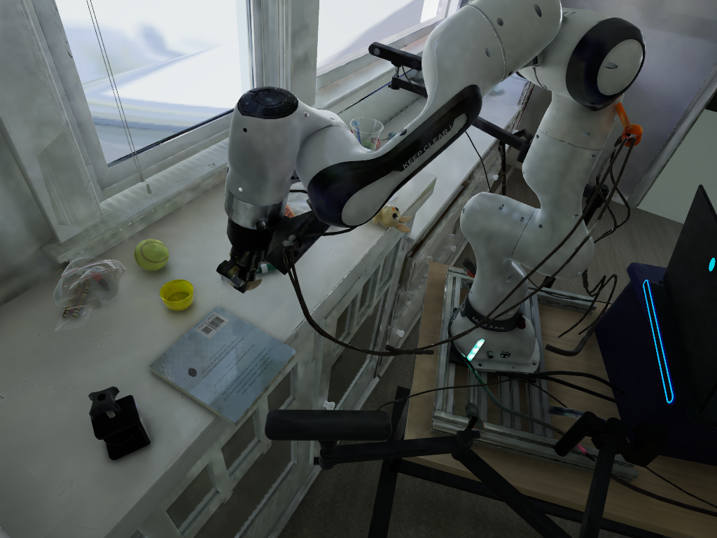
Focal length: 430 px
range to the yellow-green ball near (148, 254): 83.1 cm.
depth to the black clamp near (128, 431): 60.3 cm.
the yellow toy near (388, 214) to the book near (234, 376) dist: 52.9 cm.
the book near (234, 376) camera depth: 70.6 cm.
